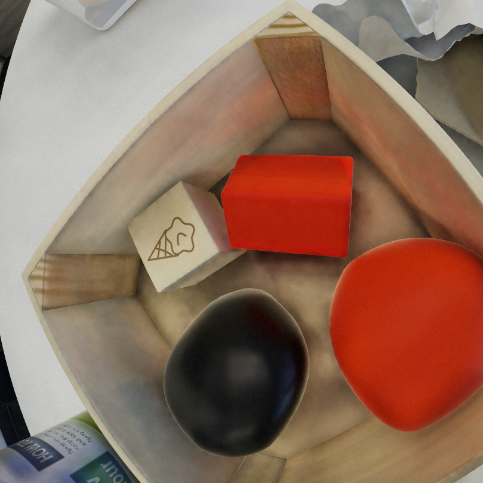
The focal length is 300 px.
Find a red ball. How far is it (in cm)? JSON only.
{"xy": [389, 316], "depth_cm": 6.7}
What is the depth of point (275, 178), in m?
0.095
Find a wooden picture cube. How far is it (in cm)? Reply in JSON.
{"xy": [188, 227], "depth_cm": 10.2}
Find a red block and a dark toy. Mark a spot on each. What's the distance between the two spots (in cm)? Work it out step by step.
Red block: at (296, 200), depth: about 8.9 cm
Dark toy: at (247, 393), depth: about 7.3 cm
Gap in the image plane: about 5.5 cm
Depth gap = 8.9 - 7.3 = 1.6 cm
Distance = sqrt(gap in the image plane^2 + depth gap^2) = sqrt(5.5^2 + 1.6^2) = 5.7 cm
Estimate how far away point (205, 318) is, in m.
0.093
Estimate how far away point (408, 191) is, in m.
0.099
